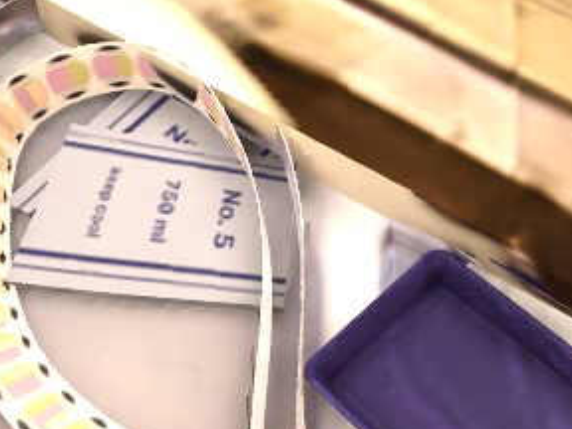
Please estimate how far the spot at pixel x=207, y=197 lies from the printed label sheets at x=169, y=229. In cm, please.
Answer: 2.0 centimetres
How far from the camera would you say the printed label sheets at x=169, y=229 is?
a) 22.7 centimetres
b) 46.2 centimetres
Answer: b
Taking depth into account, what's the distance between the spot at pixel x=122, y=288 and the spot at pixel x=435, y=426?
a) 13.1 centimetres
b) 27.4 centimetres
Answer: a
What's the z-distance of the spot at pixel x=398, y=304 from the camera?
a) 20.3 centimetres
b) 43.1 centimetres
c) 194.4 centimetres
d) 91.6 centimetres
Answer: b
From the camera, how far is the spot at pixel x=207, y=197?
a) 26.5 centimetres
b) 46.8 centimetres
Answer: b
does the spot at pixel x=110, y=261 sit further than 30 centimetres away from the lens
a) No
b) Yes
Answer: b
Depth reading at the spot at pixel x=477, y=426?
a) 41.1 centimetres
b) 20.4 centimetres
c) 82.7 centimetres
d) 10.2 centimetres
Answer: a
